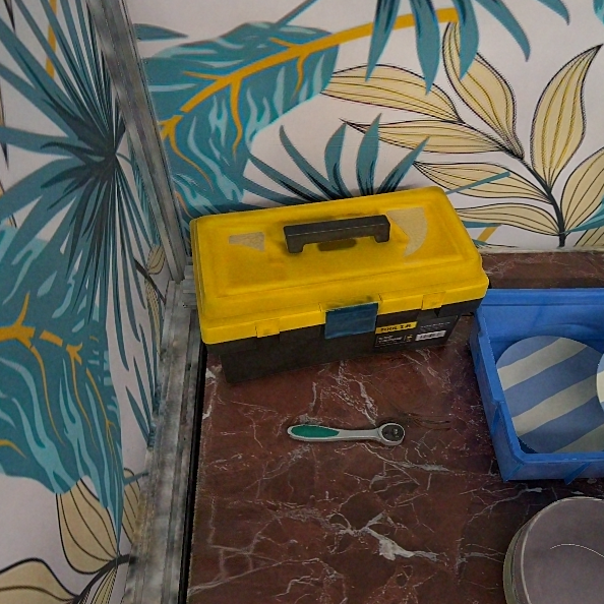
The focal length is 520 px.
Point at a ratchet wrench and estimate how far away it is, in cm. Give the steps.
Pixel: (305, 431)
Endpoints: (288, 434), (404, 434)
Size in the image = 404 - 288 = 116 px
Physical size ≈ 14.8 cm
Distance from the camera = focal length * physical size / size in the image = 520 * 14.8 / 116 = 66.3 cm
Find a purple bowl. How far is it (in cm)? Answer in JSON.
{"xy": [586, 582], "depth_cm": 54.1}
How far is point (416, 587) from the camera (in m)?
0.567
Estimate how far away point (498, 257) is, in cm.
88.3
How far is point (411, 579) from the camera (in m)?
0.571
